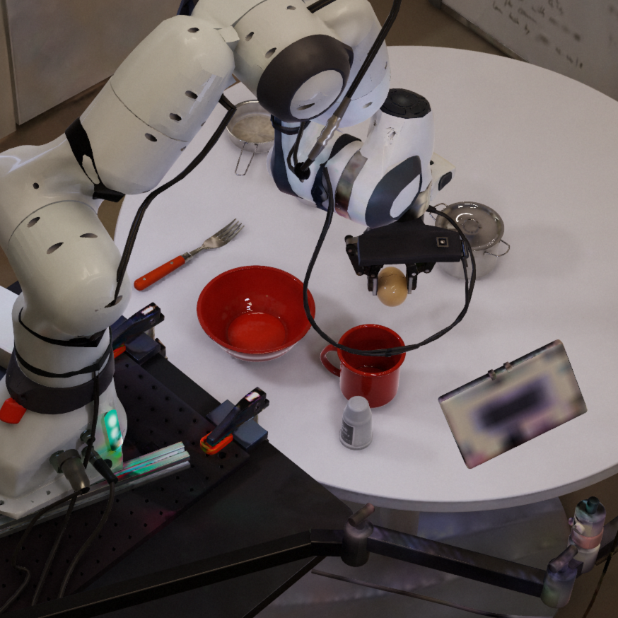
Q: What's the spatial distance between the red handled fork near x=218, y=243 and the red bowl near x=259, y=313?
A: 0.5 feet.
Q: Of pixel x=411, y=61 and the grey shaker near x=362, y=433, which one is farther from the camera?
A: Pixel x=411, y=61.
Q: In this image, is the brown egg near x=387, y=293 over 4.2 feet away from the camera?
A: Yes.
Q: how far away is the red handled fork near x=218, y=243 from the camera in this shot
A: 9.6 feet.
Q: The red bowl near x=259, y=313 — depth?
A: 9.3 feet.
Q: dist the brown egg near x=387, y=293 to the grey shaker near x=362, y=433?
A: 0.7 feet.
